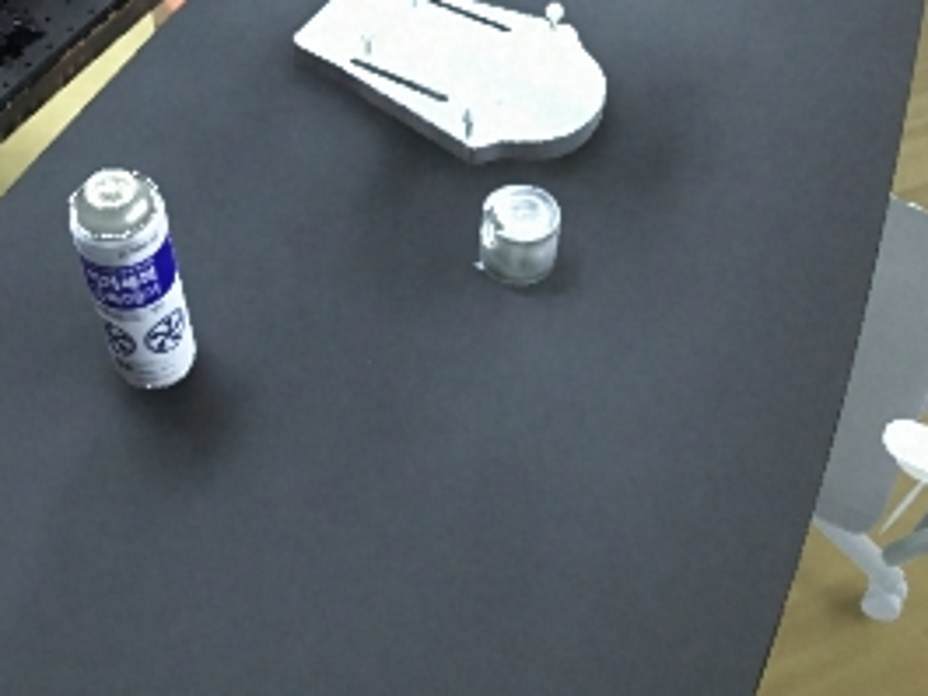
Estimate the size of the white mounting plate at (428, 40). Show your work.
Actual size ≈ 27.8 cm
Edges: (294, 46), (602, 99)
Size in the image = √((602 − 294)² + (99 − 46)²) = 313 px
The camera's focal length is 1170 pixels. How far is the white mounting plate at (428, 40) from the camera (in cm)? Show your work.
Depth = focal length × actual size ÷ size in the image = 1170 × 27.8 ÷ 313 = 103.9 cm
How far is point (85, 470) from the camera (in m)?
0.78
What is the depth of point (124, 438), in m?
0.80
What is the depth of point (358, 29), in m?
1.06
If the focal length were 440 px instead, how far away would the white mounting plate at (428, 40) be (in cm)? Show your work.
Depth = focal length × actual size ÷ size in the image = 440 × 27.8 ÷ 313 = 39.1 cm
